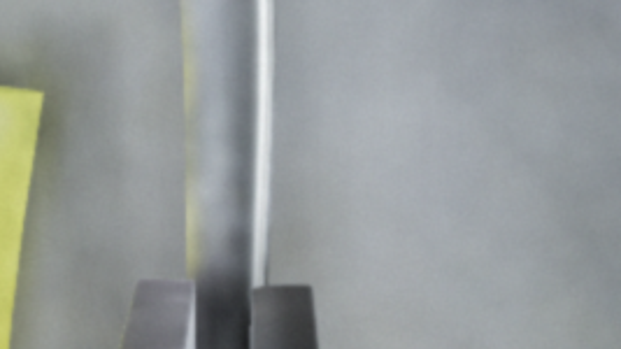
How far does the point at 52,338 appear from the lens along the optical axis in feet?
0.748

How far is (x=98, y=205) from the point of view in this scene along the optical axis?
222mm

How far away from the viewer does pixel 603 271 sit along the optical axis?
0.222 metres

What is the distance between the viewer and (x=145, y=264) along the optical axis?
0.224m

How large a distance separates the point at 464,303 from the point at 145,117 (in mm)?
54

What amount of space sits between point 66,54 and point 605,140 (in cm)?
7.7

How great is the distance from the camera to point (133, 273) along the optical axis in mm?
225

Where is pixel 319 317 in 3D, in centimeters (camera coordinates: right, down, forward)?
(0.1, 2.1, 22.6)

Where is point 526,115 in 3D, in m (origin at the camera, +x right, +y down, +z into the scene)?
(0.030, -0.008, 0.216)

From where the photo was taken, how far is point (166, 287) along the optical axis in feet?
0.571

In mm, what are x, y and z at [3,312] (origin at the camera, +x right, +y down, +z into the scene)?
(-45, 20, 223)

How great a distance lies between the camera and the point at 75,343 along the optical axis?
22.8cm

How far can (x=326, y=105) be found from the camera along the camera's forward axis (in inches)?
8.53

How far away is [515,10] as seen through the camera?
21.2cm
